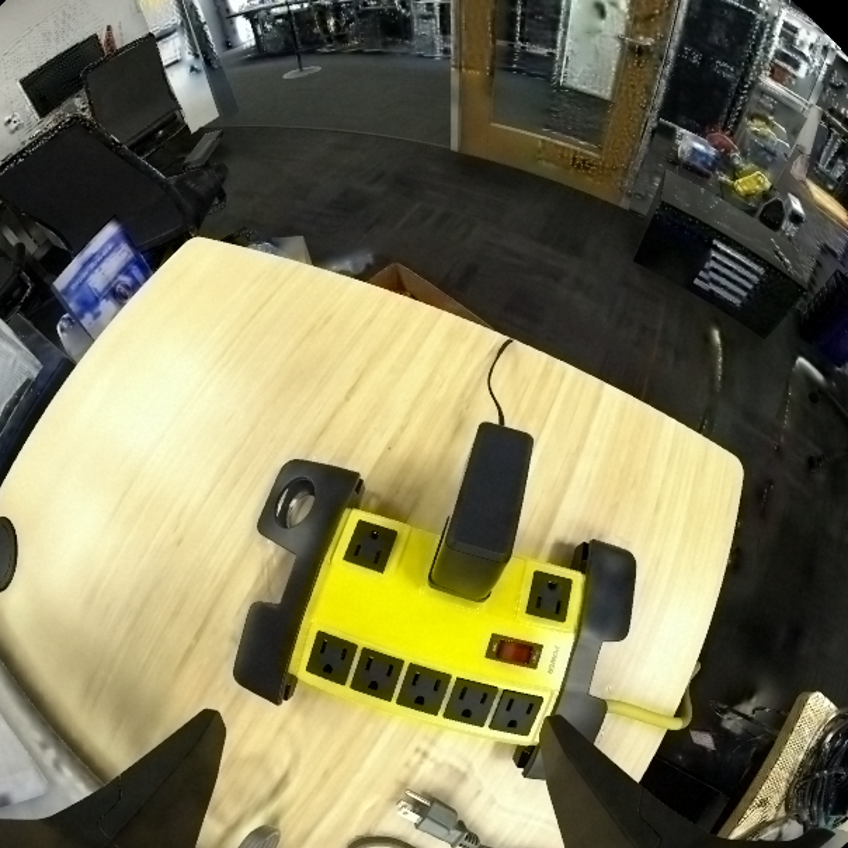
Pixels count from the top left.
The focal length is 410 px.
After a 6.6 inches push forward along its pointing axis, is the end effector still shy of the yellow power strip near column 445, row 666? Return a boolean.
false
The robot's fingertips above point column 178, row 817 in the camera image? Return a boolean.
True.
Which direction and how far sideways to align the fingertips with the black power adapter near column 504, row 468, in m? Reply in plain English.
The left-right offset of the black power adapter near column 504, row 468 with respect to the end effector is 0.055 metres to the right.
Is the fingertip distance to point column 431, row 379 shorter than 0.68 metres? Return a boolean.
true
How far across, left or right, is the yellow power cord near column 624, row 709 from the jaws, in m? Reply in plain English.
The lateral offset of the yellow power cord near column 624, row 709 from the gripper fingertips is 0.154 metres to the right.
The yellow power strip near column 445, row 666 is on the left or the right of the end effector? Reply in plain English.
To bring the tool in line with the yellow power strip near column 445, row 666, nudge it right.
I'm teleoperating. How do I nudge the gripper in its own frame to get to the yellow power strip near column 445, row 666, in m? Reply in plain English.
Using the gripper's own axes, the move from the fingertips to the yellow power strip near column 445, row 666 is 0.032 metres to the right, 0.077 metres down and 0.107 metres forward.
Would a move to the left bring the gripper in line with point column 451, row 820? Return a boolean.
false
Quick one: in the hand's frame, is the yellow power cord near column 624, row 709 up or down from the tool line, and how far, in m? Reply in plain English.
For the arm to point straight at the yellow power cord near column 624, row 709, its up/down shift in the tool frame is 0.122 metres down.
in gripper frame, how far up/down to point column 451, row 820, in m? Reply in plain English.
In gripper coordinates, the vertical correction needed to align with point column 451, row 820 is 0.188 metres down.
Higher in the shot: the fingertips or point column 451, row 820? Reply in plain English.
In the shot, the fingertips appear higher than point column 451, row 820.
